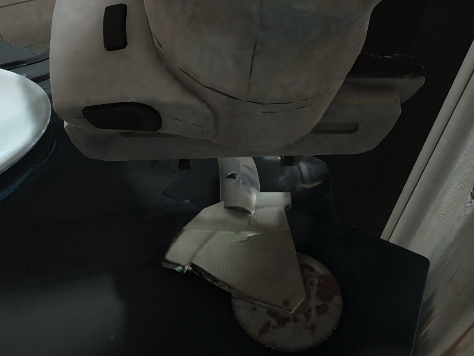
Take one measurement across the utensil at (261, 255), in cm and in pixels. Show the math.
Real size ≈ 12.7 cm
Opposite edges: (203, 209), (340, 318)
Size in pixels = √((340 - 203)² + (318 - 209)²) = 175 px
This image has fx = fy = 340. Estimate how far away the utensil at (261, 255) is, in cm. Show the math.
Depth = focal length · real size / size in pixels = 340 · 12.7 / 175 = 24.7 cm
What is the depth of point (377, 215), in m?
0.697
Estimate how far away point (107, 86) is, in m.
0.136
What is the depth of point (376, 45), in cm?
45.6
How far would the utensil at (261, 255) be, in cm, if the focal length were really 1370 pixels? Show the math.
Depth = focal length · real size / size in pixels = 1370 · 12.7 / 175 = 99.4 cm
